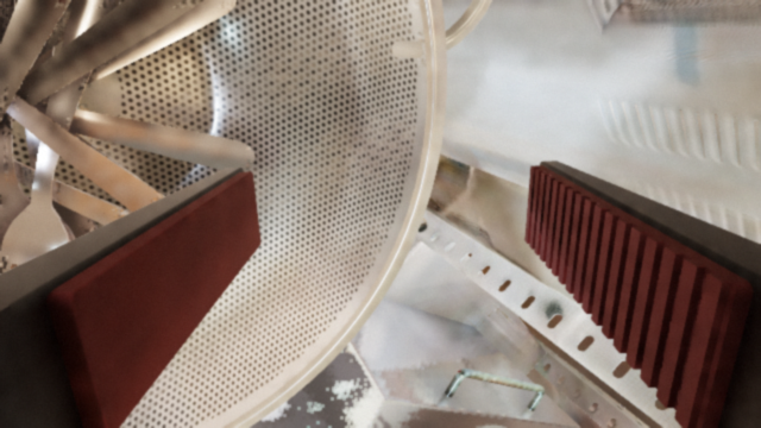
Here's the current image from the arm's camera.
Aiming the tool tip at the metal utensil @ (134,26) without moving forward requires 97mm to the left and 52mm up.
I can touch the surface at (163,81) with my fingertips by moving 108mm to the left, 32mm up and 90mm forward.
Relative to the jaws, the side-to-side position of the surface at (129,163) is 130mm to the left.
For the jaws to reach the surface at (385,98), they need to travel 2mm to the left, 26mm up and 61mm forward.
